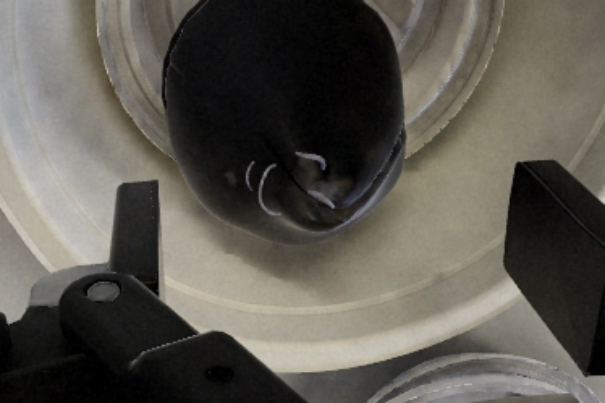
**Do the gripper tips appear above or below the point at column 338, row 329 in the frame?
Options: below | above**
above

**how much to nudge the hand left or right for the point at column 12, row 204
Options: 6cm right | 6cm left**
6cm left

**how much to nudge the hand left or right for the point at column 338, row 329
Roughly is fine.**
1cm right

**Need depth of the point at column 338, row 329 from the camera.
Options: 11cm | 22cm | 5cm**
22cm

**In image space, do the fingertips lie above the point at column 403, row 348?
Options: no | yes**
yes

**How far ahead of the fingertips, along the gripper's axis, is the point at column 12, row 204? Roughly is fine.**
2cm

